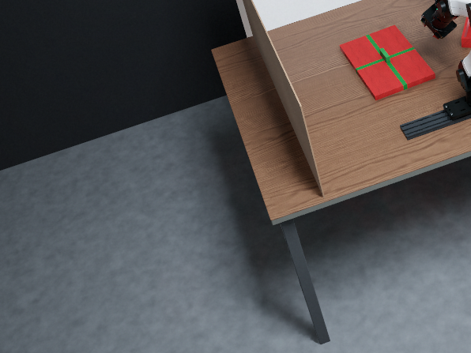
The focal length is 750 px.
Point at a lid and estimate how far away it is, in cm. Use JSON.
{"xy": [392, 61], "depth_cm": 256.0}
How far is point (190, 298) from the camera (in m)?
2.96
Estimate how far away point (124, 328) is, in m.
2.92
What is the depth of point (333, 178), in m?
2.25
